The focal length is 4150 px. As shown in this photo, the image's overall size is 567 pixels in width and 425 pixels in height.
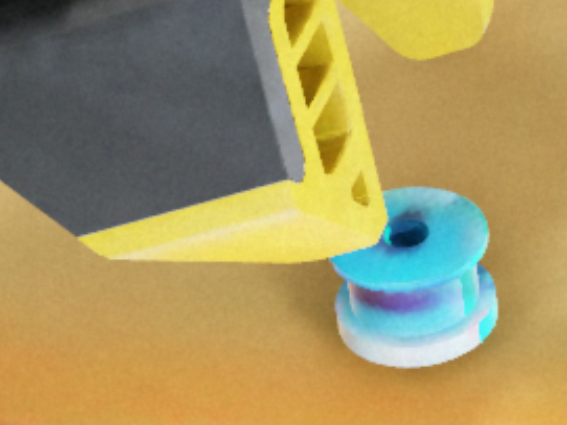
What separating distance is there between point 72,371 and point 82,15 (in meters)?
0.096

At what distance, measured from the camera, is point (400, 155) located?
2.138ft

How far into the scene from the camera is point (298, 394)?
0.606m

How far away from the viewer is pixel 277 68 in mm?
535

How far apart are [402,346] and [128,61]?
0.087 meters

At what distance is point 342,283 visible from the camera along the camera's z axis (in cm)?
62.6

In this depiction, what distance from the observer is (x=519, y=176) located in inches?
25.32

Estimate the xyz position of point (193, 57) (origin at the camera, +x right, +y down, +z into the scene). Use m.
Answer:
(-0.012, -0.020, 0.531)

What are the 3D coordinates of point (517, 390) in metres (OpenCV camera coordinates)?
(0.034, 0.026, 0.600)

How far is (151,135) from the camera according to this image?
0.543m

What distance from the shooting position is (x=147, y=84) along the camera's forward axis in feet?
1.762

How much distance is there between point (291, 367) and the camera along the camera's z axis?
611 mm

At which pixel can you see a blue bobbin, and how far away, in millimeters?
(419,317), 603 millimeters

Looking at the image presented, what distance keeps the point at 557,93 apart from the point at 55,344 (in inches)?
3.75
